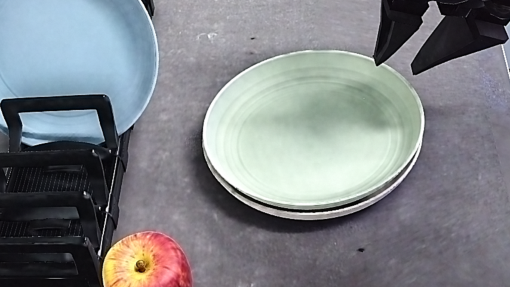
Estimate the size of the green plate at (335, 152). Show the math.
True size ~ 19.7 cm
Edges: (203, 129), (423, 129)
Size in the image = 423 - 203 = 220 px
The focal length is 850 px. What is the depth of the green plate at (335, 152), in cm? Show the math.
Distance from the camera = focal length * true size / size in the image = 850 * 19.7 / 220 = 76.1 cm
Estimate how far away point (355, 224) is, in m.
0.732
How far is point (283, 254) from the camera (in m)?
0.722
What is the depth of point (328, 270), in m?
0.703
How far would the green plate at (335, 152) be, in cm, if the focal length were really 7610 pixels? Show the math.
Distance from the camera = focal length * true size / size in the image = 7610 * 19.7 / 220 = 681.4 cm
